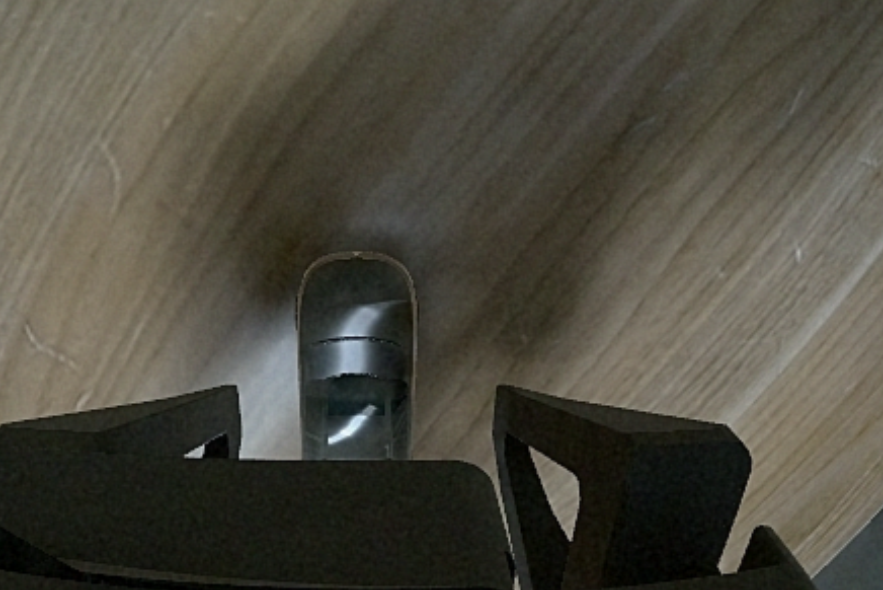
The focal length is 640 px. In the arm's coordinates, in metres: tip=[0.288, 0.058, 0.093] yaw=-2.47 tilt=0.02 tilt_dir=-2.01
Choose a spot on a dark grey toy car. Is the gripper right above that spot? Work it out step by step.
Dark grey toy car: pixel (373, 335)
Where the gripper would land: (366, 403)
Offset right in the picture ≈ 0.002 m
Offset up in the picture ≈ 0.017 m
Picture right, in the arm's axes = (cos(yaw), sin(yaw)) = (cos(-2.47), sin(-2.47)) = (-0.783, -0.622)
Picture up, in the arm's axes = (-sin(yaw), cos(yaw)) = (0.622, -0.783)
Move = offset right * picture right + offset up * picture up = 0.002 * (-0.783, -0.622) + 0.017 * (0.622, -0.783) = (0.009, -0.015) m
Goal = tip + move = (0.288, 0.058) + (0.009, -0.015) = (0.297, 0.043) m
Length of the move = sqrt(0.009^2 + (-0.015)^2) = 0.017 m
Lined up (within 0.02 m)? 0.017 < 0.02, so yes
